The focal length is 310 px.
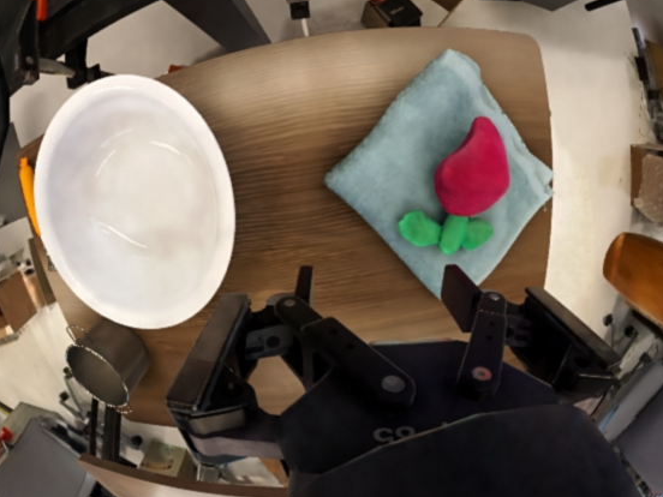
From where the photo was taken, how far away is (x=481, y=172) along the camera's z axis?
0.19 meters

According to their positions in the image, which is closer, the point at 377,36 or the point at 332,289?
the point at 377,36

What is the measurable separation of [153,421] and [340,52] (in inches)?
21.64

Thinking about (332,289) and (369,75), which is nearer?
(369,75)

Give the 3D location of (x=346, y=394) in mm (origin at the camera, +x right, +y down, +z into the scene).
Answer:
(4, 39, 75)

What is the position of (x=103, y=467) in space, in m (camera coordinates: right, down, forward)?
(-0.284, 0.281, 0.239)

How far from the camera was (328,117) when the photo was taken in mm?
239

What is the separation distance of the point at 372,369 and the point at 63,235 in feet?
0.98

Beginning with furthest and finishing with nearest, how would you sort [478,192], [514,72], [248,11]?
[248,11], [514,72], [478,192]

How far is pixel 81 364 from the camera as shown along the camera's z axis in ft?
0.91

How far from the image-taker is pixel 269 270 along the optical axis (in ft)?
0.94

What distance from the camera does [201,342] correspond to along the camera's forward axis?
8.4 cm

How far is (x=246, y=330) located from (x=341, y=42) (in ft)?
0.77

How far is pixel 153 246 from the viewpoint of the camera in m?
0.27

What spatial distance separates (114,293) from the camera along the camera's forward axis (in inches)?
9.16

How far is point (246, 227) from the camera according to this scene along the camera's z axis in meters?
0.27

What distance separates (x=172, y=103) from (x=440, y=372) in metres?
0.21
